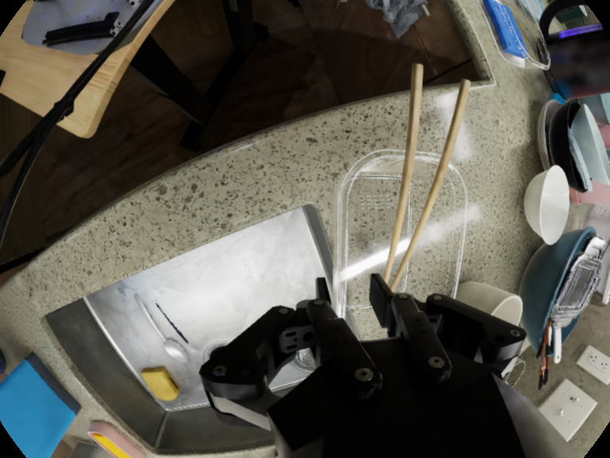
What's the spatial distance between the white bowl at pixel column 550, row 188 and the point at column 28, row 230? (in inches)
about 91.7 in

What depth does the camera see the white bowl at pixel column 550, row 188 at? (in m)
about 0.280 m

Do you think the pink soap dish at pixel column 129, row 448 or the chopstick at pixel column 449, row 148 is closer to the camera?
the chopstick

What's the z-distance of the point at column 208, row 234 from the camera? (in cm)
about 25.0 cm

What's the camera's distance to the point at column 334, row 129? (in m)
about 0.247 m

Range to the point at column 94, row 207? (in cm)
about 96.4 cm

